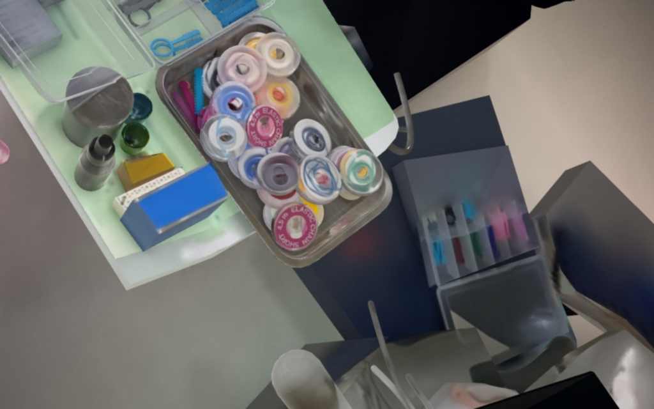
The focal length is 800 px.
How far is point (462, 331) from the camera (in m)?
1.398
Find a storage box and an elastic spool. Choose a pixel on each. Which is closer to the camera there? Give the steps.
Storage box: pixel (476, 214), depth ≈ 157.0 cm
Elastic spool: pixel (296, 231), depth ≈ 93.1 cm
Comparison: 93.1 < 157.0
Closer: elastic spool
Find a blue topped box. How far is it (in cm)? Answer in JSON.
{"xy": [142, 221], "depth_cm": 82.1}
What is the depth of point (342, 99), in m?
1.043
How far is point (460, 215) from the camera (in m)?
1.554
